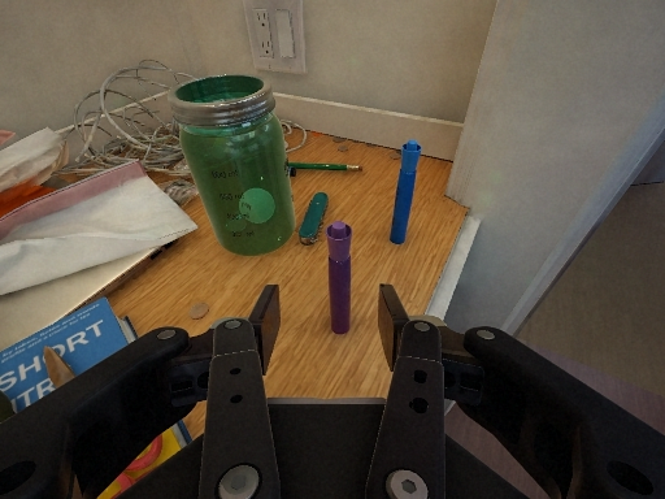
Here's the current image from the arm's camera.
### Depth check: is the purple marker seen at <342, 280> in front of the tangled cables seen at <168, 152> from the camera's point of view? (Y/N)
Y

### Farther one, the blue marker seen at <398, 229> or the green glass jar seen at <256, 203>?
blue marker

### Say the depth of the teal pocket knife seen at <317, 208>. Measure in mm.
386

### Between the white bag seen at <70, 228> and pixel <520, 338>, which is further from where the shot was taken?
pixel <520, 338>

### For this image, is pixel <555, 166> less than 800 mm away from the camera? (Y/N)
Y

